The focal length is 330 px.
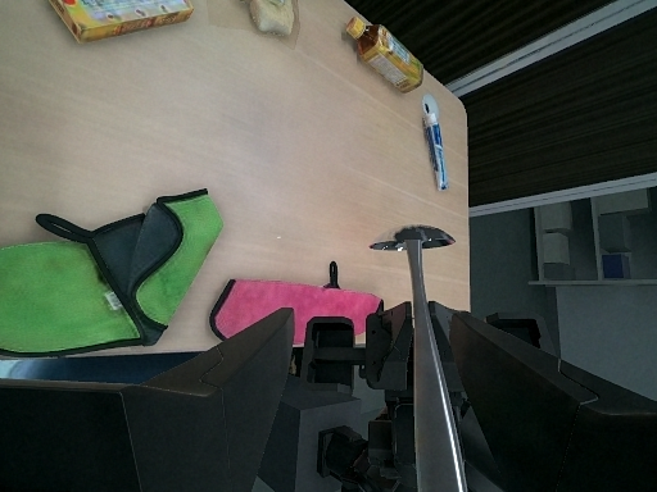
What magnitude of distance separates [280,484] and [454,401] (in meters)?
0.436

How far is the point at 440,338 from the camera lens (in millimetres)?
209

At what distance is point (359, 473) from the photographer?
17.48 inches

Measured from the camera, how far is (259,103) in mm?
536

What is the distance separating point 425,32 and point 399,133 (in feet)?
1.833

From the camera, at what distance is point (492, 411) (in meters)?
0.081

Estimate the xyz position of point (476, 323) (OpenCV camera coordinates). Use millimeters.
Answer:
(42, 22, 94)

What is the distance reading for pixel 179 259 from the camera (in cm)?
40.0

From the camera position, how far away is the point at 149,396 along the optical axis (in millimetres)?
40

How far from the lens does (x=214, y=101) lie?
1.594 ft

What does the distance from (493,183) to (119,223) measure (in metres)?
1.382

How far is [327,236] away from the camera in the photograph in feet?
1.978

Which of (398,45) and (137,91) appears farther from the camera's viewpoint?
(398,45)

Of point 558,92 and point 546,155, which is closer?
point 558,92

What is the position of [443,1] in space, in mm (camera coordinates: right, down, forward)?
(350, -744, 1010)

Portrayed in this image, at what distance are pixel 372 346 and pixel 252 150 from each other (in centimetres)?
37.9

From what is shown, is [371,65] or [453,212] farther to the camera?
[453,212]
